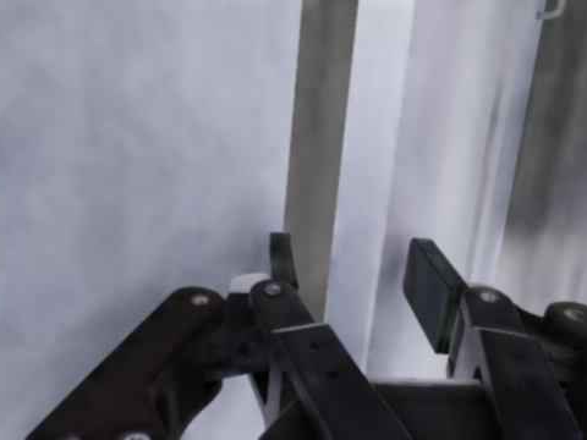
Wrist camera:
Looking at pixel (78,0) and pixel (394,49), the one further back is pixel (394,49).
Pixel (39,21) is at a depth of 8.9 cm.
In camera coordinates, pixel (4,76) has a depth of 8.5 cm.
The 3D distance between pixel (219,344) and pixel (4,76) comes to 7.4 cm.
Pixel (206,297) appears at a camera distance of 11.7 cm.
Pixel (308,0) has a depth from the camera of 27.8 cm.
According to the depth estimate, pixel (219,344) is 11.7 cm from the camera.
